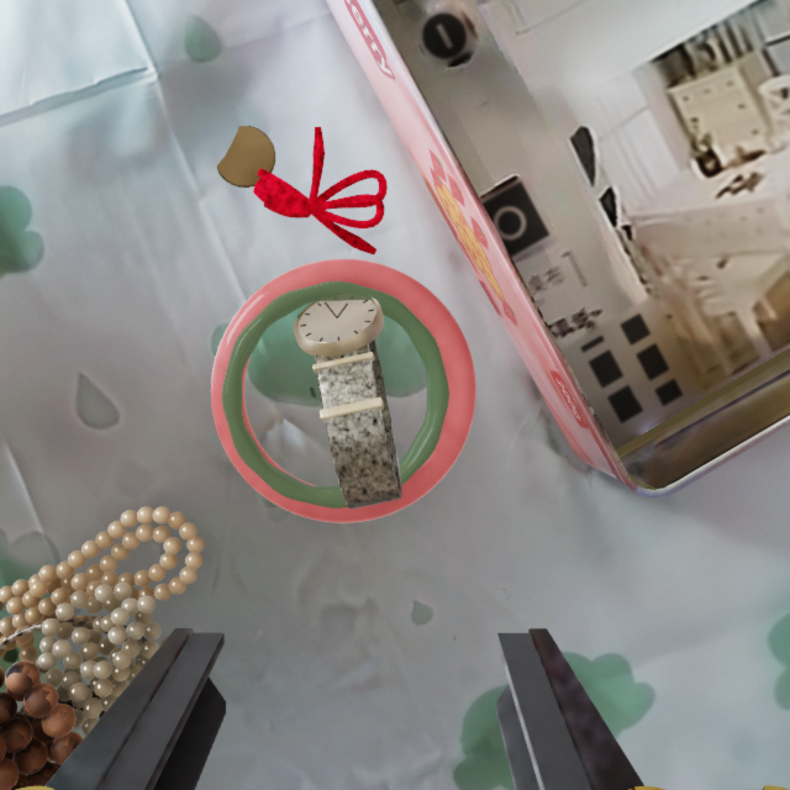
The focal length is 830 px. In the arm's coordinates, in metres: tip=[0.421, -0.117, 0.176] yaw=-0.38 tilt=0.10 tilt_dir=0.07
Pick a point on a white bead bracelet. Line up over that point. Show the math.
White bead bracelet: at (69, 680)
Where the gripper would land: (351, 571)
Error right in the picture ≈ -0.084 m
Error up in the picture ≈ -0.021 m
Picture right, in the arm's axes = (cos(yaw), sin(yaw)) = (cos(-0.38), sin(-0.38)) = (0.929, -0.371)
Picture up, in the arm's axes = (-sin(yaw), cos(yaw)) = (0.371, 0.929)
Move = error right × picture right + error up × picture up = -0.084 × (0.929, -0.371) + (-0.021) × (0.371, 0.929) = (-0.086, 0.012) m
New position = tip + move = (0.421, -0.117) + (-0.086, 0.012) = (0.335, -0.105) m
Distance to move = √((-0.086)² + 0.012²) = 0.087 m
Lined up before the move (within 0.02 m)? 0.087 ≥ 0.02, so no
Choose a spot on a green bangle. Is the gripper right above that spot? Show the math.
Green bangle: at (261, 468)
Where the gripper would land: (351, 571)
Error right in the picture ≈ -0.028 m
Error up in the picture ≈ 0.040 m
Picture right, in the arm's axes = (cos(yaw), sin(yaw)) = (cos(-0.38), sin(-0.38)) = (0.929, -0.371)
Picture up, in the arm's axes = (-sin(yaw), cos(yaw)) = (0.371, 0.929)
Move = error right × picture right + error up × picture up = -0.028 × (0.929, -0.371) + 0.040 × (0.371, 0.929) = (-0.011, 0.048) m
New position = tip + move = (0.421, -0.117) + (-0.011, 0.048) = (0.410, -0.069) m
Distance to move = √((-0.011)² + 0.048²) = 0.049 m
Lined up (within 0.02 m)? 0.049 ≥ 0.02, so no
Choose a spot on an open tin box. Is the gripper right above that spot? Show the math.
Open tin box: at (749, 406)
Where the gripper would land: (351, 571)
Error right in the picture ≈ 0.128 m
Error up in the picture ≈ 0.058 m
Picture right, in the arm's axes = (cos(yaw), sin(yaw)) = (cos(-0.38), sin(-0.38)) = (0.929, -0.371)
Picture up, in the arm's axes = (-sin(yaw), cos(yaw)) = (0.371, 0.929)
Move = error right × picture right + error up × picture up = 0.128 × (0.929, -0.371) + 0.058 × (0.371, 0.929) = (0.140, 0.006) m
New position = tip + move = (0.421, -0.117) + (0.140, 0.006) = (0.561, -0.111) m
Distance to move = √(0.140² + 0.006²) = 0.140 m
Lined up (within 0.02 m)? 0.140 ≥ 0.02, so no
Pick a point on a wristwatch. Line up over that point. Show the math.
Wristwatch: at (362, 428)
Where the gripper would land: (351, 571)
Error right in the picture ≈ 0.001 m
Error up in the picture ≈ 0.054 m
Picture right, in the arm's axes = (cos(yaw), sin(yaw)) = (cos(-0.38), sin(-0.38)) = (0.929, -0.371)
Picture up, in the arm's axes = (-sin(yaw), cos(yaw)) = (0.371, 0.929)
Move = error right × picture right + error up × picture up = 0.001 × (0.929, -0.371) + 0.054 × (0.371, 0.929) = (0.021, 0.050) m
New position = tip + move = (0.421, -0.117) + (0.021, 0.050) = (0.442, -0.067) m
Distance to move = √(0.021² + 0.050²) = 0.054 m
Lined up before the move (within 0.02 m)? 0.054 ≥ 0.02, so no
